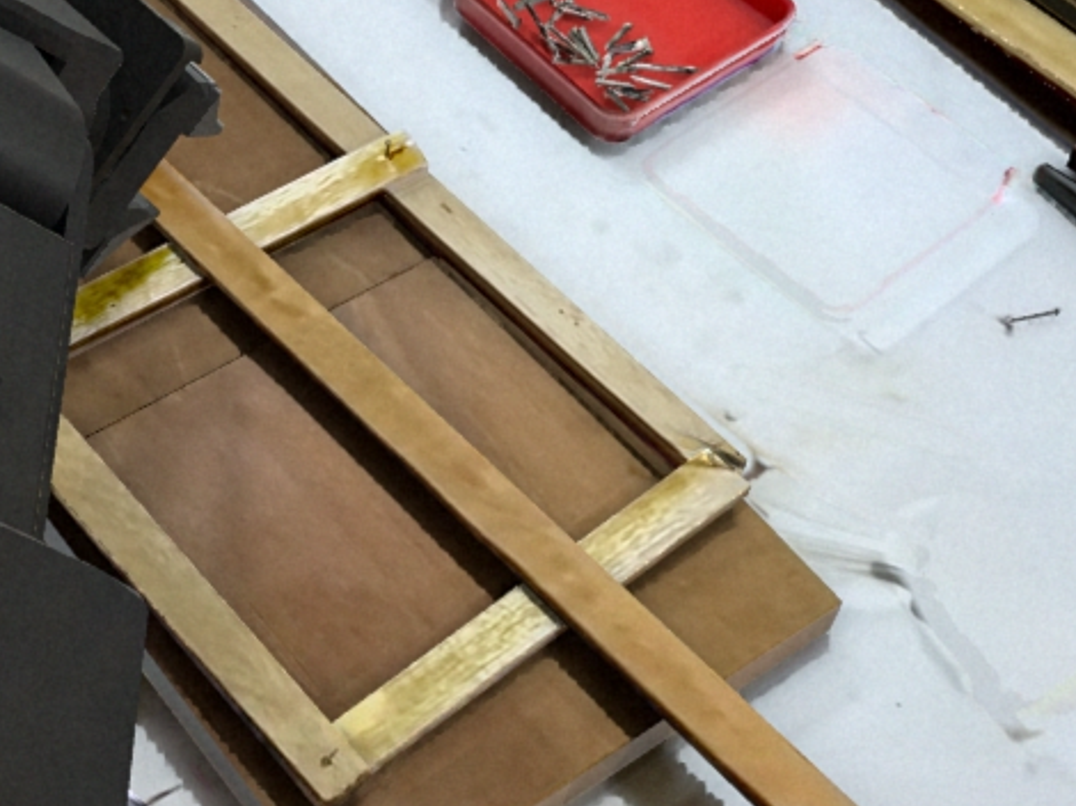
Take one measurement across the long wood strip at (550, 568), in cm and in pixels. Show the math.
Physical size ≈ 2.4 cm
Edge pixels: (529, 590), (575, 543)
Apparent size = √((575 − 529)² + (590 − 543)²) = 66 px
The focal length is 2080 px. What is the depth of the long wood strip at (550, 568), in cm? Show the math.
Depth = focal length × physical size ÷ apparent size = 2080 × 2.4 ÷ 66 = 75.6 cm
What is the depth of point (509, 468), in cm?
77.6
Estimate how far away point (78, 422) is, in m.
0.78
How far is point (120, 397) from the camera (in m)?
0.79
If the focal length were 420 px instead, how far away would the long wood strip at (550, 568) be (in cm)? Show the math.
Depth = focal length × physical size ÷ apparent size = 420 × 2.4 ÷ 66 = 15.3 cm
